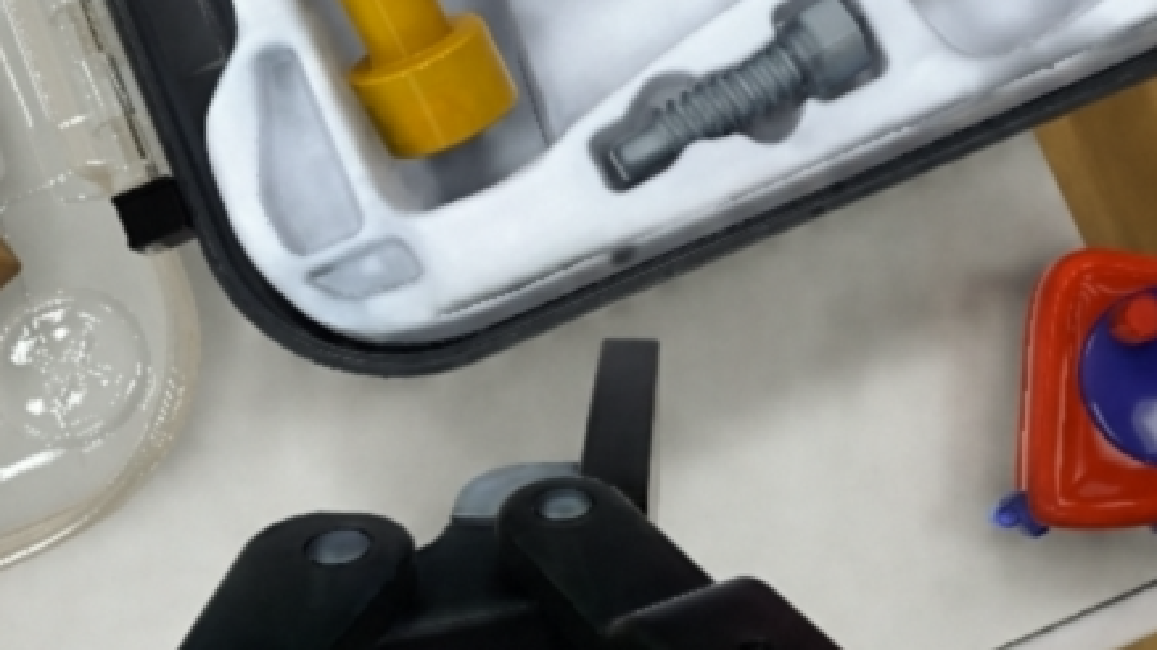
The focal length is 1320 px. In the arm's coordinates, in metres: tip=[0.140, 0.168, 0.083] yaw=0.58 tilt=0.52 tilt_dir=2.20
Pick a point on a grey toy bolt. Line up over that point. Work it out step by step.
Grey toy bolt: at (714, 109)
Spot straight below the gripper: (870, 418)
Gap right in the picture ≈ -0.034 m
Gap up in the picture ≈ 0.054 m
Picture right, in the arm's axes = (cos(yaw), sin(yaw)) = (cos(0.58), sin(0.58)) = (0.836, 0.548)
Picture up, in the arm's axes = (-sin(yaw), cos(yaw)) = (-0.548, 0.836)
Move = gap right · picture right + gap up · picture up = -0.034 · (0.836, 0.548) + 0.054 · (-0.548, 0.836) = (-0.058, 0.027) m
Goal = tip + move = (0.140, 0.168) + (-0.058, 0.027) = (0.082, 0.195) m
Distance to move = √((-0.058)² + 0.027²) = 0.064 m
Lined up before moving (within 0.02 m)? 0.064 ≥ 0.02, so no
